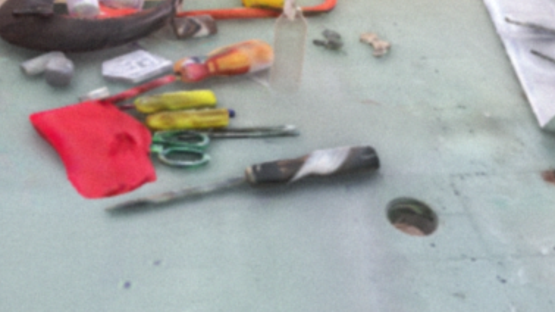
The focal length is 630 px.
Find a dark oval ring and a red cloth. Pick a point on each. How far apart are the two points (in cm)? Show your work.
Dark oval ring: pixel (18, 13), depth ≈ 70.2 cm
Red cloth: pixel (119, 165), depth ≈ 56.5 cm
Gap across the image ≈ 20.9 cm
Depth gap = 70.2 - 56.5 = 13.7 cm
Distance = √(gap across the image² + depth gap²) = √(20.9² + 13.7²) = 25.0 cm
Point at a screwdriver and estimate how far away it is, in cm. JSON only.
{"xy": [323, 161], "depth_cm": 55.0}
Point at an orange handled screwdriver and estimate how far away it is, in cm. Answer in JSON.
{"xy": [241, 58], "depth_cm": 66.8}
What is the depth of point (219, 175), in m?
0.563
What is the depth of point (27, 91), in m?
0.665
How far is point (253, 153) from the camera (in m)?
0.587
